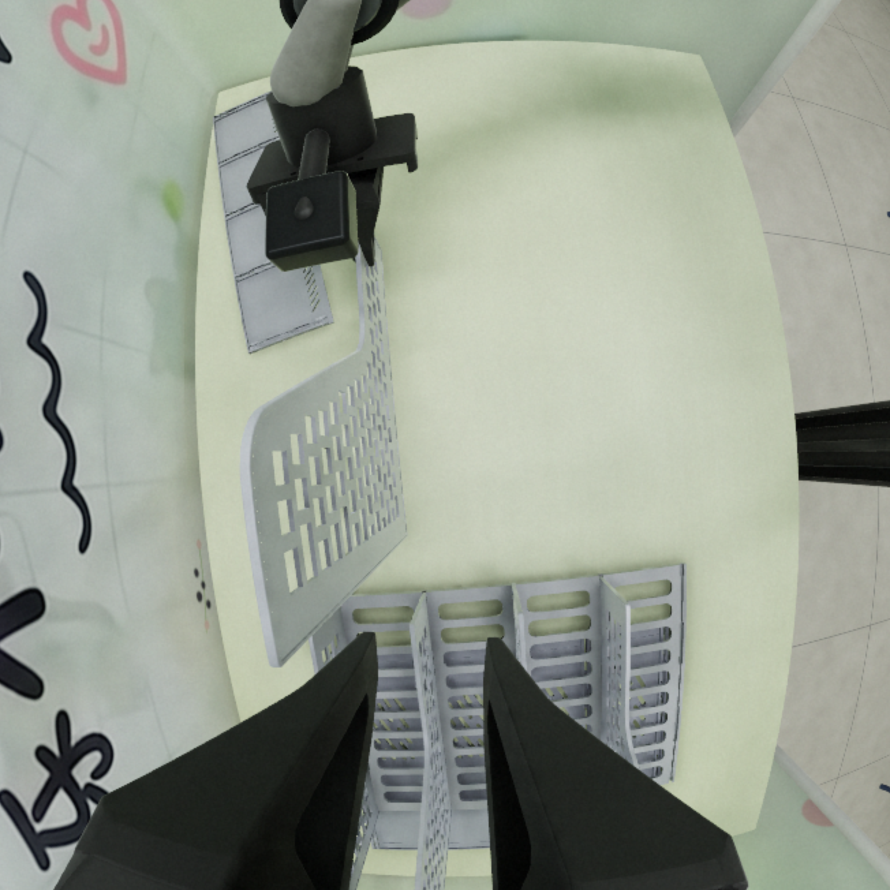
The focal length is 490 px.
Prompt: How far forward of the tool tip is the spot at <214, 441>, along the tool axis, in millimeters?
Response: Roughly 335 millimeters.

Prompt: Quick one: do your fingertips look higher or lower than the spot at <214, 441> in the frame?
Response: Lower.

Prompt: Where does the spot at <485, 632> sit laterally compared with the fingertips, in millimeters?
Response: Right: 33 millimeters.

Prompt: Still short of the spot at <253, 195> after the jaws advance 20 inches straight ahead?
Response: No.

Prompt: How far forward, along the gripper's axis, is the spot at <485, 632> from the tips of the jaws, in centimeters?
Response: Roughly 26.3 centimeters.

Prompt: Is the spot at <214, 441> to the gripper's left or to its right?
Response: Left.

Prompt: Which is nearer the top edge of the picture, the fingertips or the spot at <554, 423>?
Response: The spot at <554, 423>.

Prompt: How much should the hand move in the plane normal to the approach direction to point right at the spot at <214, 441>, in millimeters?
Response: Left: 231 millimeters, down: 56 millimeters.

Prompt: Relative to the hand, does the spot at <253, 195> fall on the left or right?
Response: Left.

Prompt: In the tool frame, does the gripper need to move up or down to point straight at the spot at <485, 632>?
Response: Down.

